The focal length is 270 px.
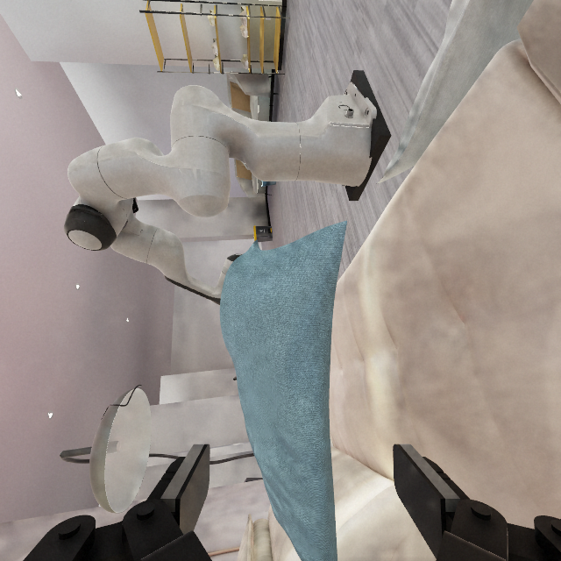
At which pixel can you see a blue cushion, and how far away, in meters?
(287,431), 0.276 meters

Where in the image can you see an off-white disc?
(124, 470)

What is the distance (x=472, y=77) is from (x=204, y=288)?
0.768 meters

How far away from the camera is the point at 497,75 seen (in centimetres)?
32.8

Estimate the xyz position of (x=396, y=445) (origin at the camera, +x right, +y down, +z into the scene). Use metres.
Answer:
(0.052, 0.075, 0.120)

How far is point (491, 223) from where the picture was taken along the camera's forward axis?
33.8 cm

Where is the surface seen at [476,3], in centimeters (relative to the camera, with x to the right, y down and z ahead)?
(27.2, -38.4, 37.0)

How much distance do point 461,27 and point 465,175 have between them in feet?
0.755

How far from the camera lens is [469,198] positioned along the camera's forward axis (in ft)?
1.201

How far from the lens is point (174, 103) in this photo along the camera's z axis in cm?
50.2

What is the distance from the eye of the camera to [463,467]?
40.2 centimetres

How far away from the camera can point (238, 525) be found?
58.92 inches

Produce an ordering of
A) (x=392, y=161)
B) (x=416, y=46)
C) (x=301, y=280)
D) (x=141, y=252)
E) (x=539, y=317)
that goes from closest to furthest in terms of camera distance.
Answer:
(x=301, y=280)
(x=539, y=317)
(x=392, y=161)
(x=141, y=252)
(x=416, y=46)

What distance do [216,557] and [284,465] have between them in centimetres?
143.1

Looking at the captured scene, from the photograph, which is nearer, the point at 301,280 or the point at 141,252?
the point at 301,280

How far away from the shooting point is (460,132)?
1.247ft

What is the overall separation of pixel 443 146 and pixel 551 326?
0.945 feet

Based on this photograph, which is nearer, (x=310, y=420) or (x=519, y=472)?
(x=310, y=420)

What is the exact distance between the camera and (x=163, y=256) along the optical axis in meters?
0.745
